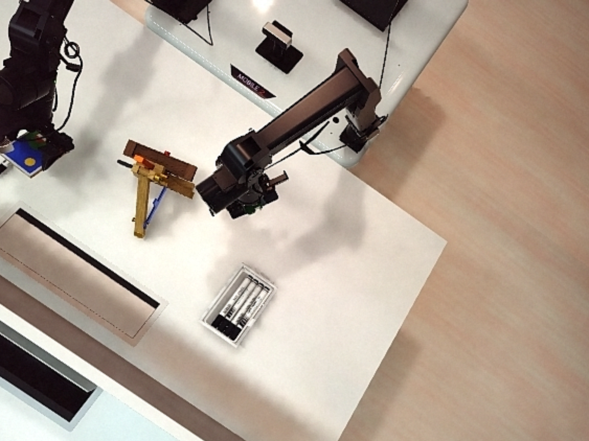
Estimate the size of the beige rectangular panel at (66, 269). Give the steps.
True size: about 36.7 cm
Edges: (2, 226), (144, 323)
Apparent size = sqrt((144 - 2)^2 + (323 - 226)^2) = 172 px
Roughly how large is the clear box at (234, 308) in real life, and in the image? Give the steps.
True size: about 16.4 cm
Edges: (217, 334), (260, 273)
Apparent size = sqrt((260 - 217)^2 + (334 - 273)^2) = 75 px
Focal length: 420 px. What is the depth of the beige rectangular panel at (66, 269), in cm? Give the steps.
Distance from the camera = focal length * true size / apparent size = 420 * 36.7 / 172 = 89.6 cm
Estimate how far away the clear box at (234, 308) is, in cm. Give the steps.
Distance from the camera = focal length * true size / apparent size = 420 * 16.4 / 75 = 91.8 cm
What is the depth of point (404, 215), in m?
1.124
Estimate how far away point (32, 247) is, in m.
0.908
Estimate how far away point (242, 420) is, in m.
0.917
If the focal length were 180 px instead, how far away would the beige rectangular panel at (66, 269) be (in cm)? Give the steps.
Distance from the camera = focal length * true size / apparent size = 180 * 36.7 / 172 = 38.4 cm
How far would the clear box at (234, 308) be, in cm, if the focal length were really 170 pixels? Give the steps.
Distance from the camera = focal length * true size / apparent size = 170 * 16.4 / 75 = 37.2 cm
